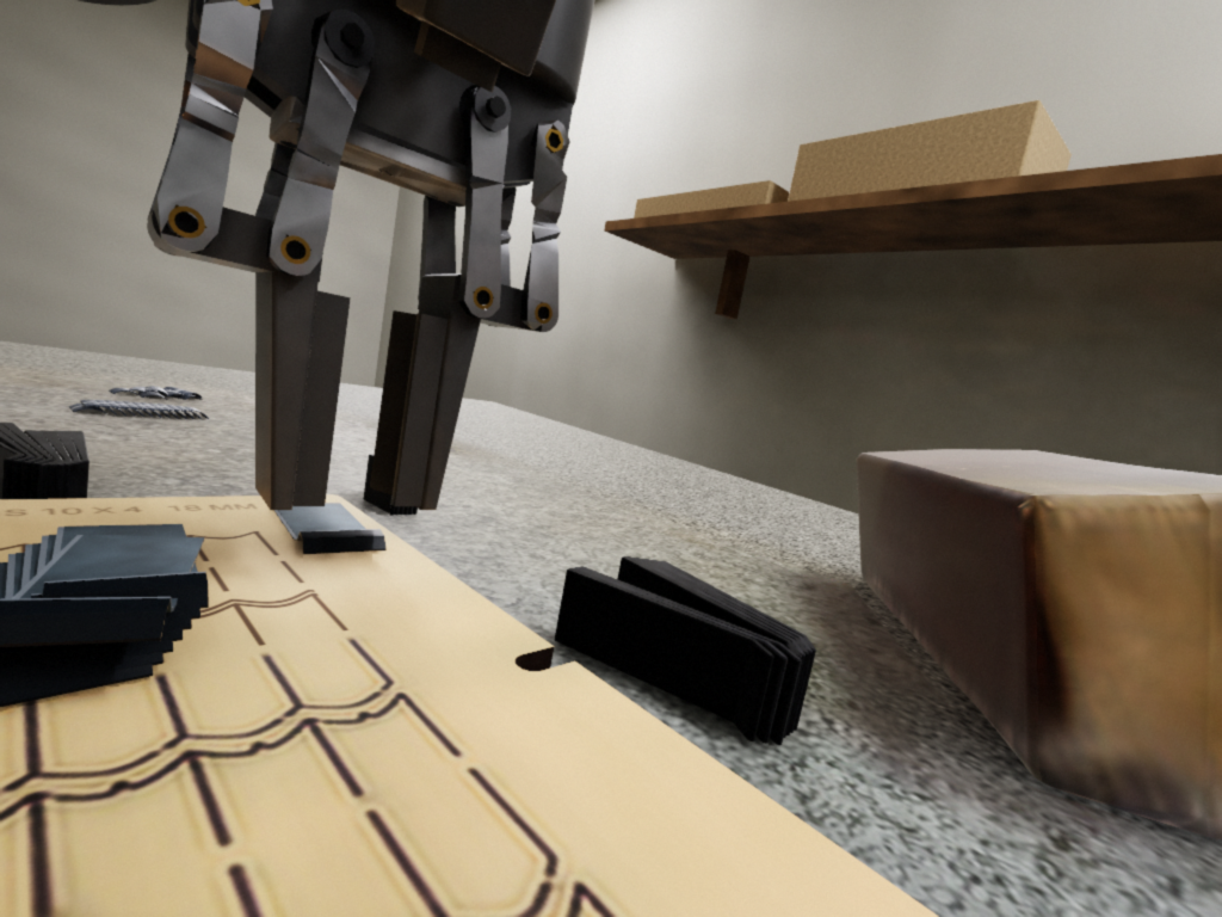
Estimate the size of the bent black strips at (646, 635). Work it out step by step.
Real size ≈ 6.7 cm
Edge pixels: (563, 592), (764, 696)
Apparent size = √((764 - 563)² + (696 - 592)²) = 226 px
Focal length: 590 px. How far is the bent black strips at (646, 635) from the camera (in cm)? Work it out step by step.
Distance = focal length · real size / apparent size = 590 · 6.7 / 226 = 17.5 cm
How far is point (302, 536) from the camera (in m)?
0.17
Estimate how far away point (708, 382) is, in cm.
130.8
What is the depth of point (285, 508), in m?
0.15
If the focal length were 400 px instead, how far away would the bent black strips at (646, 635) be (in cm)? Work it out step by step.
Distance = focal length · real size / apparent size = 400 · 6.7 / 226 = 11.9 cm
